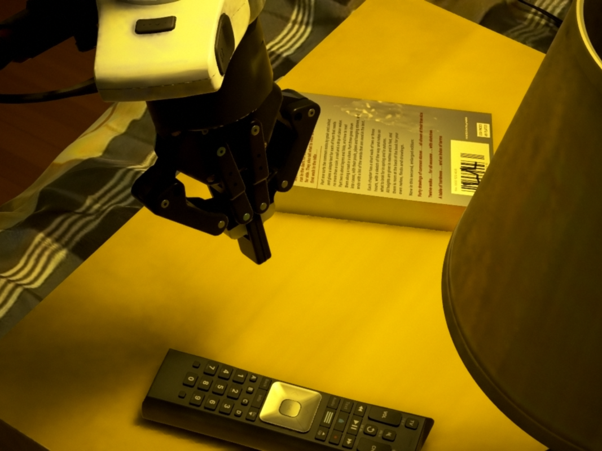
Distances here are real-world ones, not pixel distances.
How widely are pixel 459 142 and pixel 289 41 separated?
78.3cm

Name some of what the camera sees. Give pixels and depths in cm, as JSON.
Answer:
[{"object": "remote", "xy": [222, 394], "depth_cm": 88.8}]

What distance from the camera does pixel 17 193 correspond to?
2.496 m

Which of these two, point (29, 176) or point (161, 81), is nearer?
point (161, 81)

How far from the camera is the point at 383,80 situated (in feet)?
3.747

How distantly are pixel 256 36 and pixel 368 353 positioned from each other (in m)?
0.280

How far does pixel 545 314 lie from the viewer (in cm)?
59.4

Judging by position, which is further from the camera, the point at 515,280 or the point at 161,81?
the point at 161,81

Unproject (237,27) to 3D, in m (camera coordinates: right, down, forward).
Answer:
(-0.033, -0.104, 0.719)

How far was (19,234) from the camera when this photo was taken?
153.3 cm

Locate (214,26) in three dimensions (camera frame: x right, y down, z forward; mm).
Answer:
(-44, -100, 691)

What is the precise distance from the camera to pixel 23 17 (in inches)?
30.69

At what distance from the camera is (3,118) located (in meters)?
2.627

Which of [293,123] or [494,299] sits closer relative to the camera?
[494,299]

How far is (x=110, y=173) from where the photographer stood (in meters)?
1.604

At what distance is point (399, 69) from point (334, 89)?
0.203ft

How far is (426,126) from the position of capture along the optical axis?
1.066m

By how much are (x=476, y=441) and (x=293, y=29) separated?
3.333 ft
